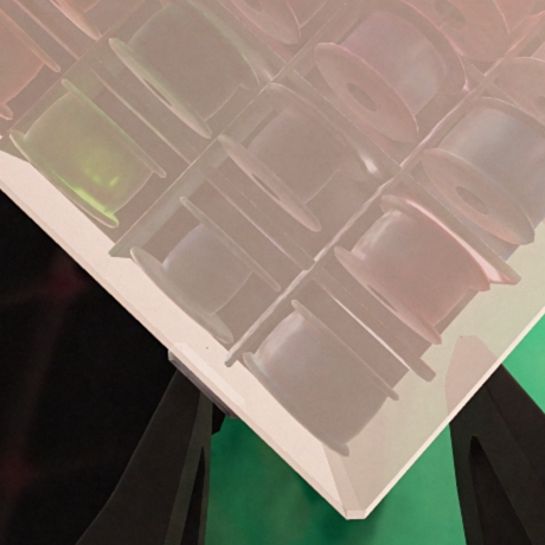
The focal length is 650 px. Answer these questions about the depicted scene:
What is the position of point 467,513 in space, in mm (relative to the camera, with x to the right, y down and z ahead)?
(30, 37, 106)

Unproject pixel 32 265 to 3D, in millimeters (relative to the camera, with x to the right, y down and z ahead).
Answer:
(-58, -2, 158)

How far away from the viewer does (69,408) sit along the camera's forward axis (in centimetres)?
15.8

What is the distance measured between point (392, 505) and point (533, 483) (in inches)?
2.15

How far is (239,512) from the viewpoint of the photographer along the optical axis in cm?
13.9

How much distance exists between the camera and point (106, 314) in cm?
15.8

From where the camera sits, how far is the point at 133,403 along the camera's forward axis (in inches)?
6.23

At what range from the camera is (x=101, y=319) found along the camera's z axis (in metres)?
0.158

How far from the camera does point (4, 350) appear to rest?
0.158 m

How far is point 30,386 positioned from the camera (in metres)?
0.158

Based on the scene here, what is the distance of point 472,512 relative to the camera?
104 mm

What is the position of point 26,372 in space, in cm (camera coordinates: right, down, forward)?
(-5.8, 2.3, 15.8)

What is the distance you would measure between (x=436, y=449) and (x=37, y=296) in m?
0.097

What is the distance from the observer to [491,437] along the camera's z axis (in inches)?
3.66

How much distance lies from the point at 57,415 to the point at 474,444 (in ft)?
0.323

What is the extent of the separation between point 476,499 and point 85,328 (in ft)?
0.316

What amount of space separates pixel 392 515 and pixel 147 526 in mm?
69
